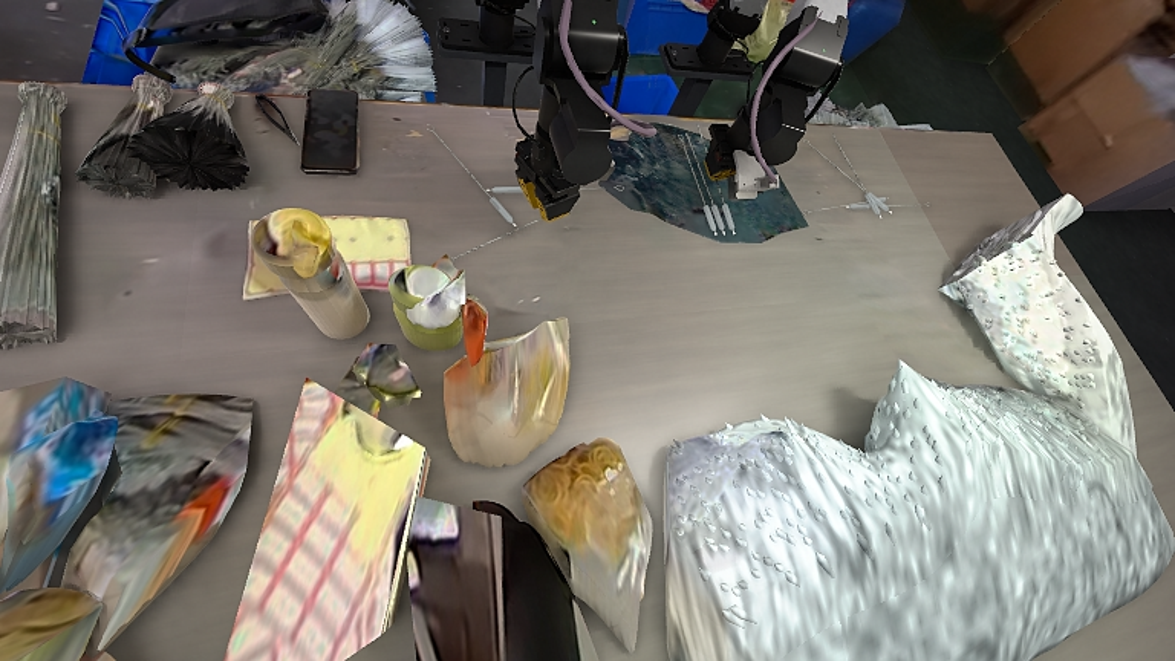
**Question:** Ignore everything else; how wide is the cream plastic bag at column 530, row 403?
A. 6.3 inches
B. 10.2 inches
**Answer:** A

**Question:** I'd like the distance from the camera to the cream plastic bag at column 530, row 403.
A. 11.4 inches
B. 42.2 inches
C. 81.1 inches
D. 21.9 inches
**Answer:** D

